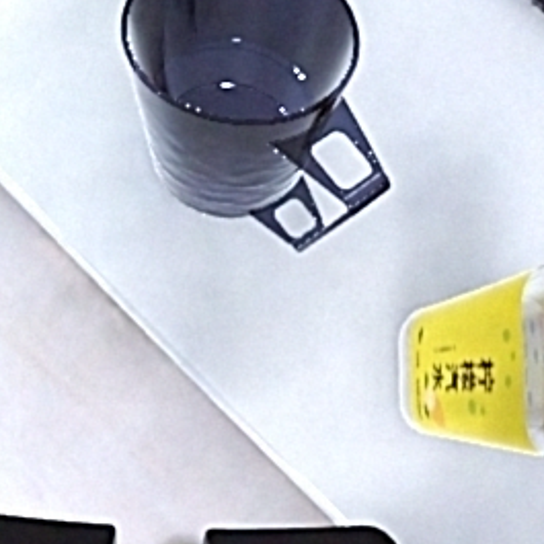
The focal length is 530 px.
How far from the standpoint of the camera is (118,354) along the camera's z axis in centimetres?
26.7

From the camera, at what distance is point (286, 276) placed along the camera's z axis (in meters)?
0.234

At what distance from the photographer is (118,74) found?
245mm

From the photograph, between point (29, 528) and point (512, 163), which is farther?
point (512, 163)

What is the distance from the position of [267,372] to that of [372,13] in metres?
0.205

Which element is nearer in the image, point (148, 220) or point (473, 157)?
point (148, 220)

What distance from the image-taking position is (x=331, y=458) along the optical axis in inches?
8.68

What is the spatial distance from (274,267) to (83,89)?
130 mm

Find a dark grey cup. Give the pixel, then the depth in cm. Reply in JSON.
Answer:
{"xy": [253, 70], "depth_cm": 21.2}

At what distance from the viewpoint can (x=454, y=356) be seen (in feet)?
0.572

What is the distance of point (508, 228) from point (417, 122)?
71mm

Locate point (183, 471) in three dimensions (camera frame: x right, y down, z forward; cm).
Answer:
(-4.4, 10.5, 26.0)

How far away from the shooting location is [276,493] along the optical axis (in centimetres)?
26.4

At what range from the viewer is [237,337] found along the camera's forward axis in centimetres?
22.5

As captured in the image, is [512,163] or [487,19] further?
[487,19]

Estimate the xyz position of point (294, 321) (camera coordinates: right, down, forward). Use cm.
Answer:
(1.0, 2.1, 23.0)

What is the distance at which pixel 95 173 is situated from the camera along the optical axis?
0.232 metres

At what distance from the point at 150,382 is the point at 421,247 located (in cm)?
15.4
